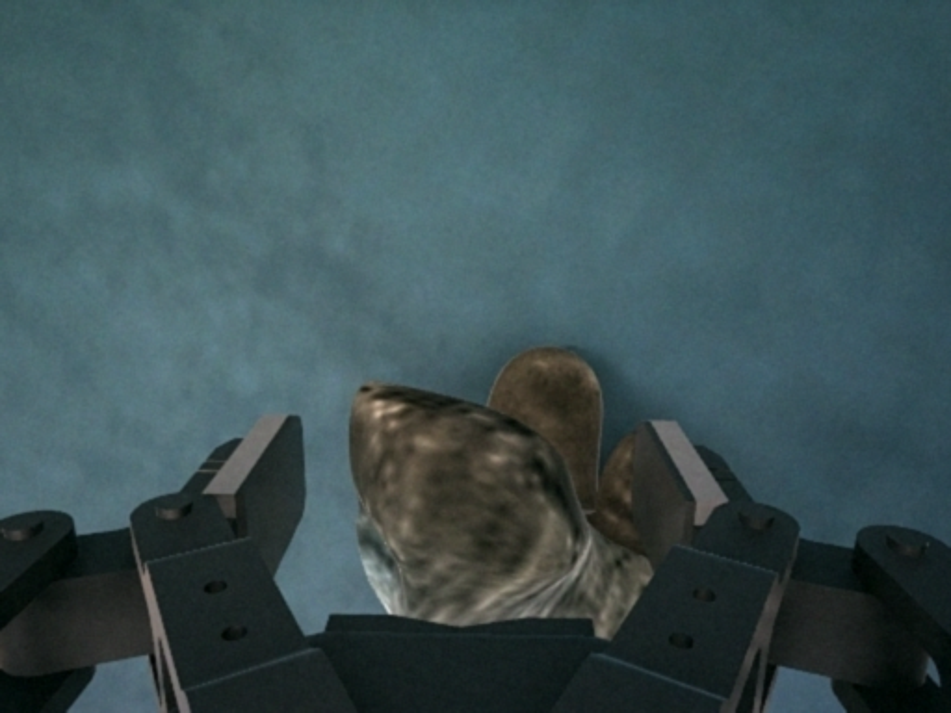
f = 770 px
### Tell me how much farther the gripper must advance to line up with the spot at (550, 394).
(a) 0.5cm (b) 3.9cm (c) 1.0cm (d) 2.0cm
(b) 3.9cm

### how much left or right till im lined up with the spot at (569, 491)
(a) left 2.1cm (b) right 2.1cm
(b) right 2.1cm

### To center the spot at (550, 394) on the gripper's axis, what sideways and vertical motion is required (cm)?
Right 2.0cm / up 0.1cm.

### How much further along its pointing direction must the tool tip go to reach the level of the spot at (582, 390)?
(a) 4.2cm (b) 2.4cm
(a) 4.2cm

### How much up or down, in end-effector terms, separates the jaws' aim from the spot at (569, 491) (cm)?
Down 0.9cm.

### Side of the spot at (582, 390) with respect to the end effector: left or right?
(a) right (b) left
(a) right

